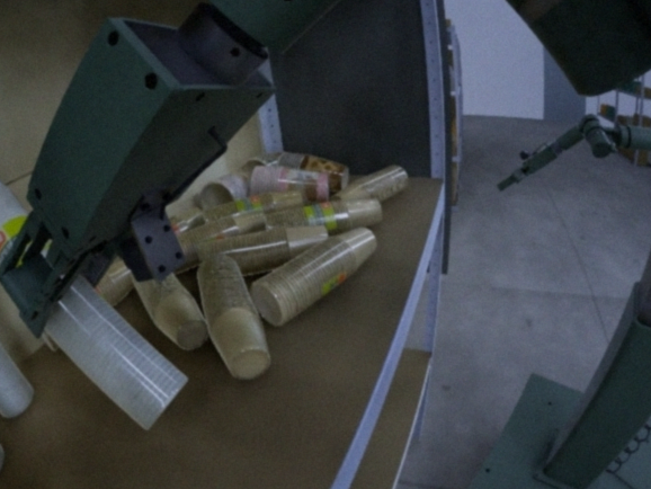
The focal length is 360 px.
Looking through the camera, the point at (x=91, y=81) is about 9 cm away.
The z-distance from the camera to the point at (x=474, y=394) is 131 cm.
Relative to the point at (x=285, y=481), the point at (x=449, y=194) is further back by 52 cm.
A string stretched from the point at (x=449, y=194) to the point at (x=421, y=442) would measure 95 cm.
The distance between the lens and the point at (x=421, y=442) is 116 cm.
In this image, the depth of the point at (x=136, y=233) is roughly 15 cm.
The point at (x=599, y=41) lies at roughly 7 cm from the camera.
